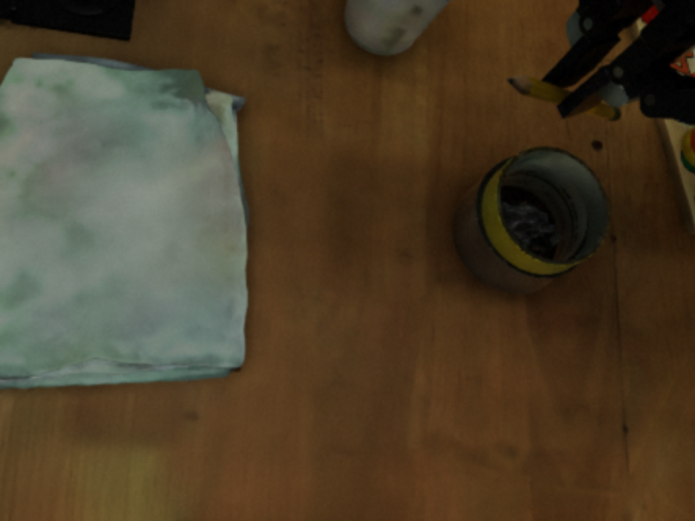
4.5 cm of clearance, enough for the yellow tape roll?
No

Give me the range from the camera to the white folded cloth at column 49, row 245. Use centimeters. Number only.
48.4

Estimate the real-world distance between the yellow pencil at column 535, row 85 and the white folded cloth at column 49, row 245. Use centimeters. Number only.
31.6

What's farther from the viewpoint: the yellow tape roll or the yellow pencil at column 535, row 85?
yellow tape roll

